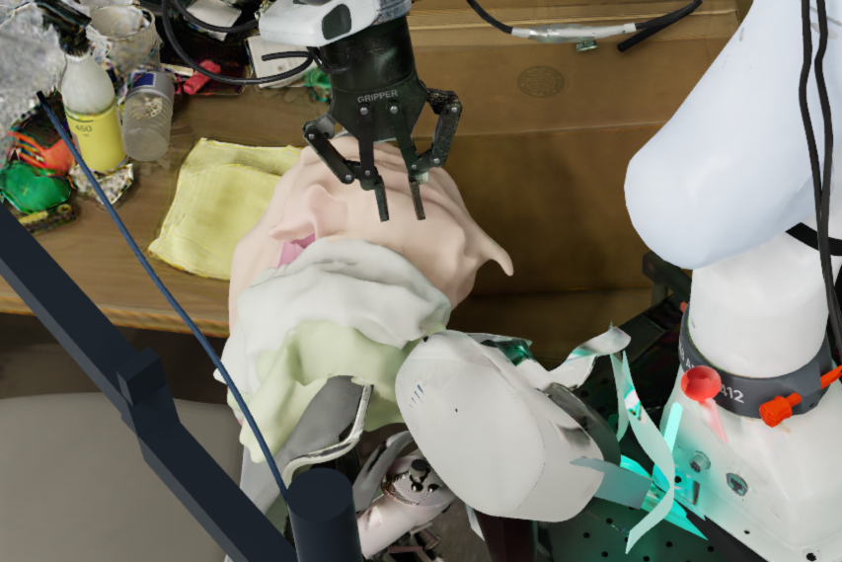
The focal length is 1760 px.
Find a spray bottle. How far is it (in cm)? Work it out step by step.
Position in the image: (95, 123)
Endpoints: (61, 88), (108, 74)
Size in the image = sqrt((108 - 61)**2 + (88 - 74)**2) = 49 px
Actual size ~ 6.0 cm
Distance = focal length * actual size / size in the image = 1760 * 6.0 / 49 = 215.5 cm
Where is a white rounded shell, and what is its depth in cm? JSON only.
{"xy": [484, 389], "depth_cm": 133.1}
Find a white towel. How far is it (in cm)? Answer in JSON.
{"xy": [389, 281], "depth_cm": 159.3}
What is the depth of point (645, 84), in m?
1.94
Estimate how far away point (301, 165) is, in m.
1.71
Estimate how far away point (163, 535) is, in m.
2.03
